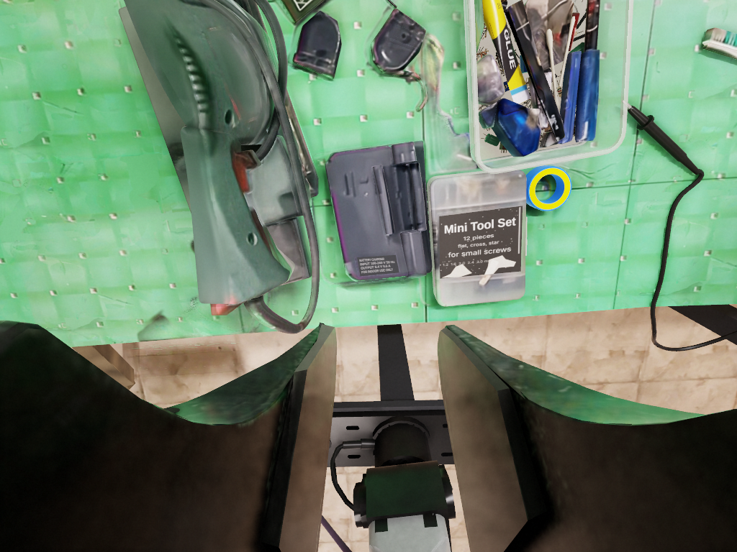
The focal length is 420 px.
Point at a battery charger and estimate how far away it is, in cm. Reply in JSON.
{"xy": [399, 247], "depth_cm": 39.4}
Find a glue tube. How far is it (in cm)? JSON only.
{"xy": [494, 29], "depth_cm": 33.7}
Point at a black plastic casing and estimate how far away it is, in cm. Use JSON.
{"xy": [394, 41], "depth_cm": 35.7}
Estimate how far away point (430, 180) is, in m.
0.389
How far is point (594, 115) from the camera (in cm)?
35.8
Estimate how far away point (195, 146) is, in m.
0.274
